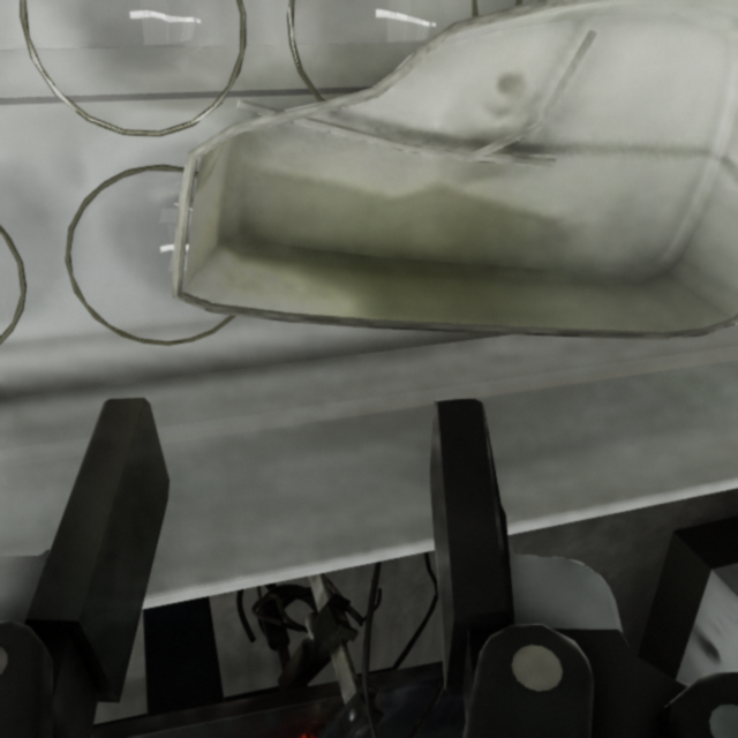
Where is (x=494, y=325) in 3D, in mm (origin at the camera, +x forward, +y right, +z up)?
(176, 29, 10)

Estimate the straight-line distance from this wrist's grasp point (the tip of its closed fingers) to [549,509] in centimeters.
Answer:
6.4

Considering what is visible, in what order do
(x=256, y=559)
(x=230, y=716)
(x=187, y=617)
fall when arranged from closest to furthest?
(x=256, y=559), (x=230, y=716), (x=187, y=617)

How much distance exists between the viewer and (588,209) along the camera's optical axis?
0.198m

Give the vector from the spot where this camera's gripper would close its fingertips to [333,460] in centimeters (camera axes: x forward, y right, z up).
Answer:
(5.3, 0.3, -1.1)

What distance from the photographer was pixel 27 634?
3.20 inches

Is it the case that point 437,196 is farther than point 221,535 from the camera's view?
Yes

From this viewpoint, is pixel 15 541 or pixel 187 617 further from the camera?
pixel 187 617

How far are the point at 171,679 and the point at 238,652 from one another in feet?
4.101

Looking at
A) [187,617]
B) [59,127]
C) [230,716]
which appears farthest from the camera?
[187,617]

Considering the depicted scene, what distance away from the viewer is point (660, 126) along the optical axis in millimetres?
193

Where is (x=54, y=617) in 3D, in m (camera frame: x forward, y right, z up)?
(0.086, -0.035, -0.028)

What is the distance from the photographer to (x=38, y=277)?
7.33 inches

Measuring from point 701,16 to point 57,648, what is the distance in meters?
0.188

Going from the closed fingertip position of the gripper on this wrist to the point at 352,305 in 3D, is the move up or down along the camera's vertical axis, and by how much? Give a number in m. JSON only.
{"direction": "up", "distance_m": 0.024}

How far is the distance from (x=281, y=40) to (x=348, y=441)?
9.4cm

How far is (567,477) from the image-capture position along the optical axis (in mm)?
169

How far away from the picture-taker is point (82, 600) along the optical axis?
87 mm

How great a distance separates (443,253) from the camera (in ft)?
0.628

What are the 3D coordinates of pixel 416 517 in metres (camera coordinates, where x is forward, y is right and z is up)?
(0.156, 0.010, -0.030)

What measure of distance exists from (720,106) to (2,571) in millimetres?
191

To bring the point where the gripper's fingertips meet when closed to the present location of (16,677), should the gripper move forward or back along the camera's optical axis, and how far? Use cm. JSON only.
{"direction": "back", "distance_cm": 4.4}

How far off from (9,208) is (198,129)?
0.154 ft

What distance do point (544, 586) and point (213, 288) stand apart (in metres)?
0.095

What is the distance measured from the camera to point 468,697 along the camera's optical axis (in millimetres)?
88

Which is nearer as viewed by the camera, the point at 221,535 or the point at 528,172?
the point at 221,535

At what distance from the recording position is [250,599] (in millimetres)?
1867
